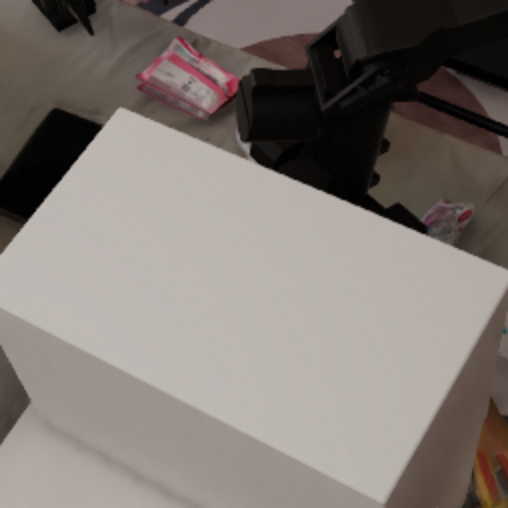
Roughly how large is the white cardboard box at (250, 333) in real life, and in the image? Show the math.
True size ≈ 36.4 cm
Edge pixels: (34, 215), (467, 451)
Apparent size = √((467 - 34)² + (451 - 215)²) = 493 px
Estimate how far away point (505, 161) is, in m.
1.368
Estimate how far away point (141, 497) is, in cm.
96.7
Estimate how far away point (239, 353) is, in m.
0.775
